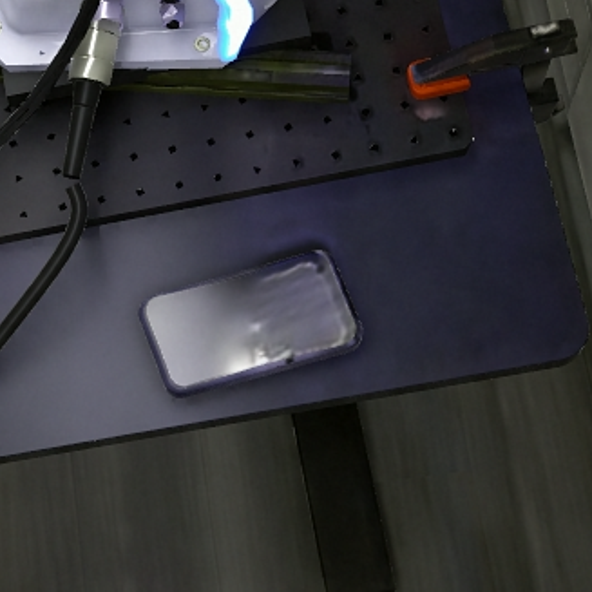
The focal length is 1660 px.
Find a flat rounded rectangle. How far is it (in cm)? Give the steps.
Pixel: (267, 306)
Edges: (152, 351), (349, 296)
Apparent size = sqrt((349 - 152)^2 + (351 - 296)^2) = 205 px
Physical size: about 12.6 cm
Depth = focal length * physical size / apparent size = 1660 * 12.6 / 205 = 102.0 cm
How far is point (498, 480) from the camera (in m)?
1.90
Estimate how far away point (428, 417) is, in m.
1.93
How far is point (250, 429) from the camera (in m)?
1.94
